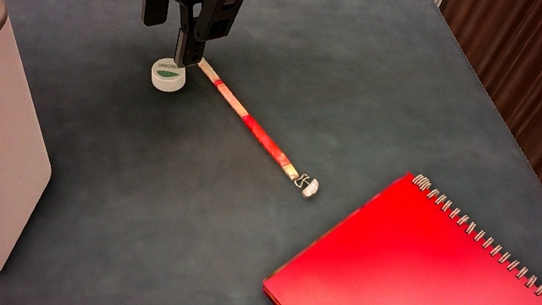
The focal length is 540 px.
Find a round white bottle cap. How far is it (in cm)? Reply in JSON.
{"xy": [168, 73], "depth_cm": 49.8}
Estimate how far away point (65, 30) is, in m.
0.536
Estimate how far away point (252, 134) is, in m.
0.486
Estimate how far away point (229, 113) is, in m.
0.497
